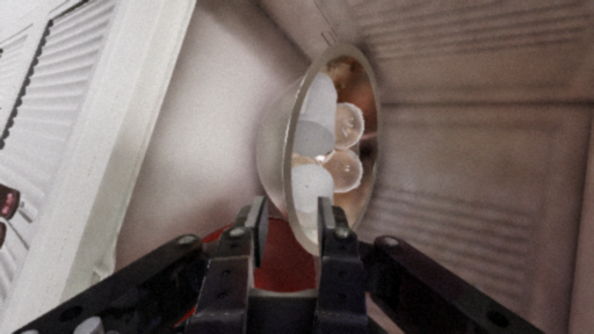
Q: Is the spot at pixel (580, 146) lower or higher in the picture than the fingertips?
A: The spot at pixel (580, 146) is higher in the picture.
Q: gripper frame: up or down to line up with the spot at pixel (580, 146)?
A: Move up.
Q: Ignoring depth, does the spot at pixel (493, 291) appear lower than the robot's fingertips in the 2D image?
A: Yes.
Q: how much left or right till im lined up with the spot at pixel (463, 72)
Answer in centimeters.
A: That's 17.0cm right.
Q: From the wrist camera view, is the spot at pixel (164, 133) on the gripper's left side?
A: yes
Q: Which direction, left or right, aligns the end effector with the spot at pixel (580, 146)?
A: For the spot at pixel (580, 146), it's right.
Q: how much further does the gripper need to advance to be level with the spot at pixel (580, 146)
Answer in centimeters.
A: 10.7cm along the approach axis.
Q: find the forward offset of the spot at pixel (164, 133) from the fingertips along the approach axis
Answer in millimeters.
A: Roughly 42mm ahead of the tips.
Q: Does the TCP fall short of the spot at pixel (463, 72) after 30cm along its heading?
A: no
